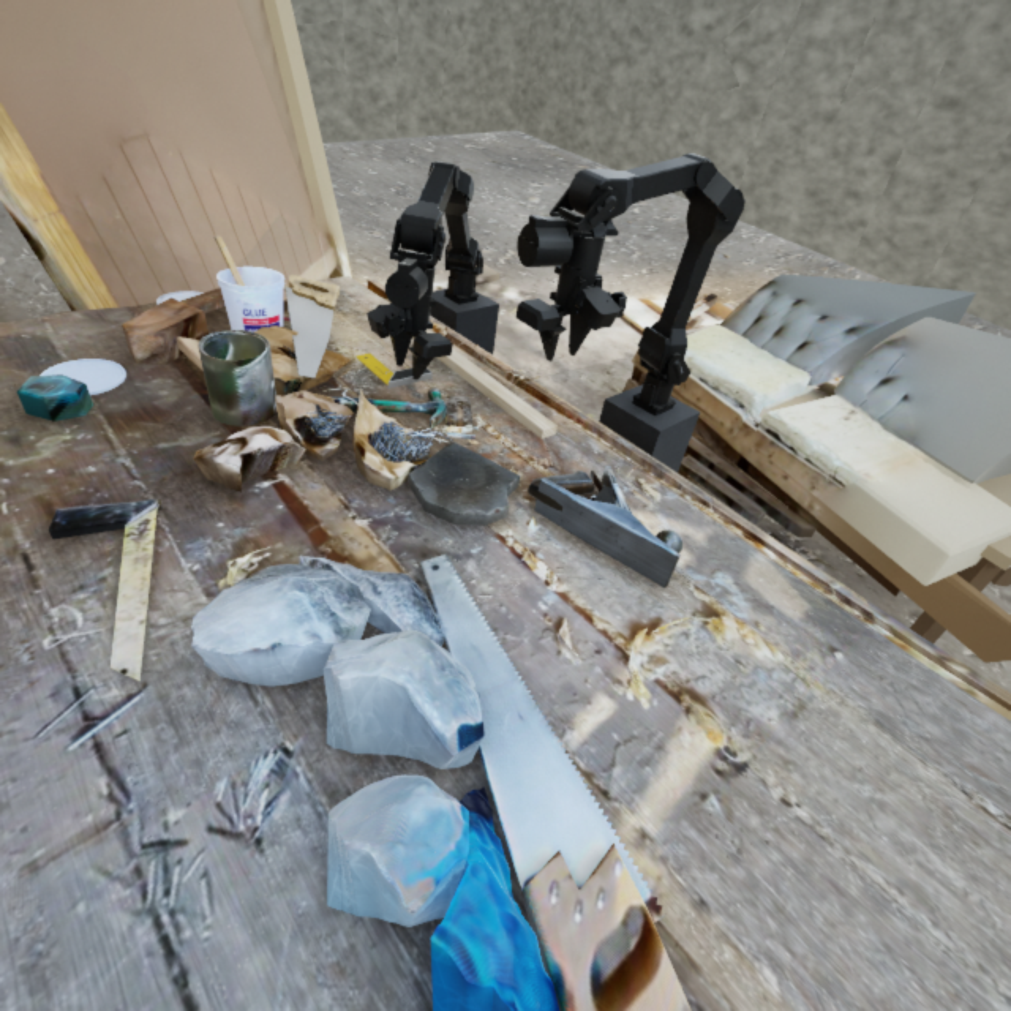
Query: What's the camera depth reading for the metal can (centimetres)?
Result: around 93.3 cm
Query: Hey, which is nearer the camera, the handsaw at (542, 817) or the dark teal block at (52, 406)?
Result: the handsaw
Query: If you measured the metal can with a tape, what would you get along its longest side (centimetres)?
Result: around 15.5 cm
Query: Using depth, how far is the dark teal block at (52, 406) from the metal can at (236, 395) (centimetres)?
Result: around 26.6 cm
